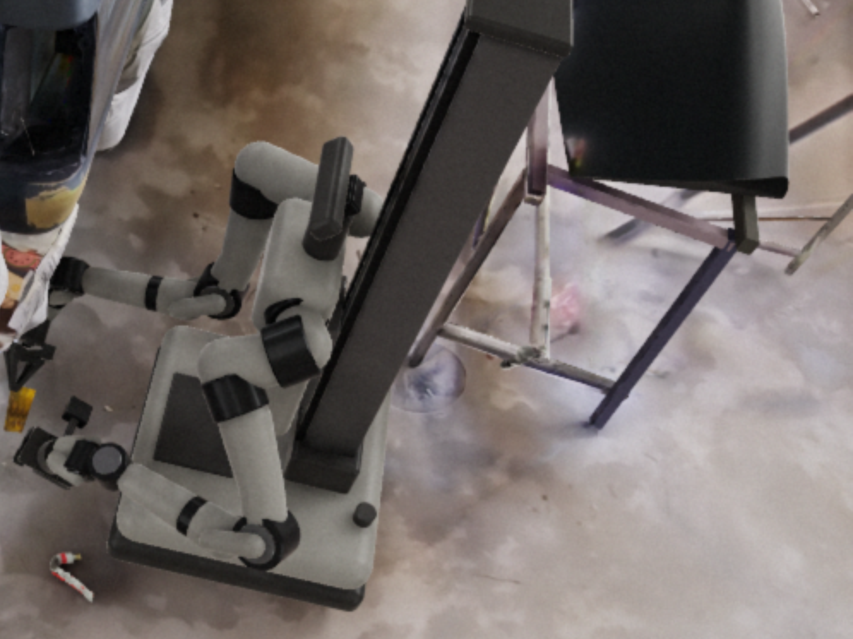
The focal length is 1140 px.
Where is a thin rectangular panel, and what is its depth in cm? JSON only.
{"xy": [16, 405], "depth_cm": 212.2}
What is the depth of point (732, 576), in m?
2.46
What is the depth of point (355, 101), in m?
3.02
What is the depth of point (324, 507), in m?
2.09
